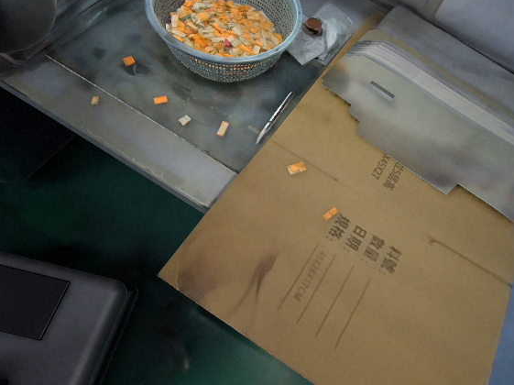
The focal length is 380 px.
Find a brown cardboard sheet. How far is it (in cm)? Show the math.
Pixel: (414, 244)
Endpoints: (267, 142), (500, 334)
Span in pixels = √((500 − 267)² + (334 − 142)²) = 302 px
Physical span ≈ 46.1 cm
Depth = focal length × physical span ÷ span in pixels = 380 × 46.1 ÷ 302 = 58.0 cm
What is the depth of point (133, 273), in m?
1.253
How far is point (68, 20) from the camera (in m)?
0.664
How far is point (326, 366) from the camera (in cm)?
50.8
